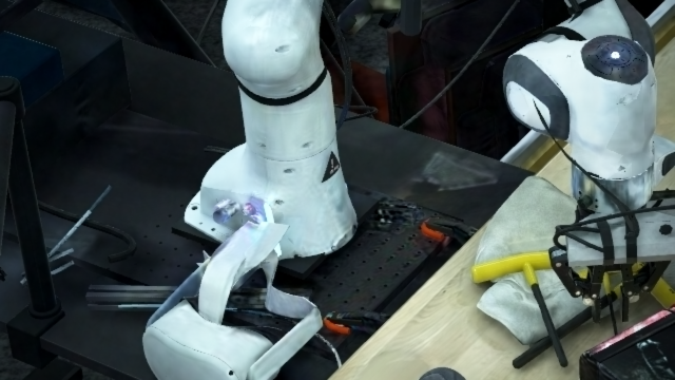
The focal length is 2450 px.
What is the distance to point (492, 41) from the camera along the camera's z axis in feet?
14.217

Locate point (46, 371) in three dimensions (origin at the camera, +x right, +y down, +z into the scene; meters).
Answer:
(-0.470, 0.293, 3.972)

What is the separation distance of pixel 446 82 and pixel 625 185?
5.647ft

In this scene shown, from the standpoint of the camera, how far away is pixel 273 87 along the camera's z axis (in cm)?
285.0

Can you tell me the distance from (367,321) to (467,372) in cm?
23.7

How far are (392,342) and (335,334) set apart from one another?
7.53 inches

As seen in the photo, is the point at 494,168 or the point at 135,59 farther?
the point at 135,59

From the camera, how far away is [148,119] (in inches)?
132.08

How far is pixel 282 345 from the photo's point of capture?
2.851 metres

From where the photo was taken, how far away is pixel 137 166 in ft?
10.715

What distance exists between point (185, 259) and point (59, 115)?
31.5 cm

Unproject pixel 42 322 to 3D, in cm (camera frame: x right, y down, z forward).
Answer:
(-36.2, 16.3, 301.6)

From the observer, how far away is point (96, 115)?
333.9 cm

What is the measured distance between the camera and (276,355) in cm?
284.8

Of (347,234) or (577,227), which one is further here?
(347,234)

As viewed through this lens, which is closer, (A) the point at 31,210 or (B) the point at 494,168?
(A) the point at 31,210

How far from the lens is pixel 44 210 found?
10.178 feet

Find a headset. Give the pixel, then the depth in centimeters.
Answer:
[210,346], 283.3 centimeters
